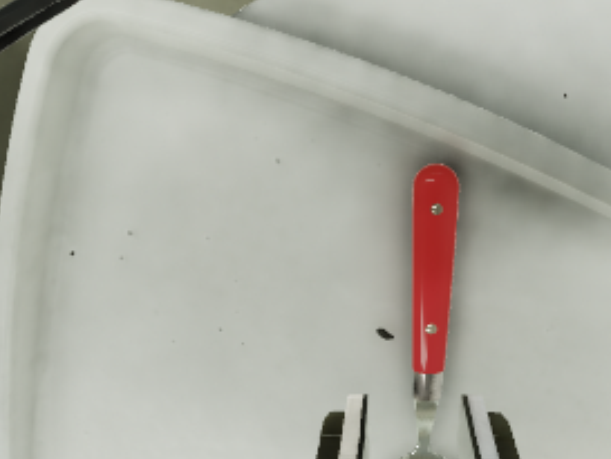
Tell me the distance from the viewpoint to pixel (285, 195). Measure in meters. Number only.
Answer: 0.236
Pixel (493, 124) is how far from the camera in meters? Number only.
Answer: 0.195
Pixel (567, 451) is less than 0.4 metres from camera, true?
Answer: yes
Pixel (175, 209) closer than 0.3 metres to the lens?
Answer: yes
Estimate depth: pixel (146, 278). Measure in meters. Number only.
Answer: 0.254
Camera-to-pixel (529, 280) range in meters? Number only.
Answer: 0.231
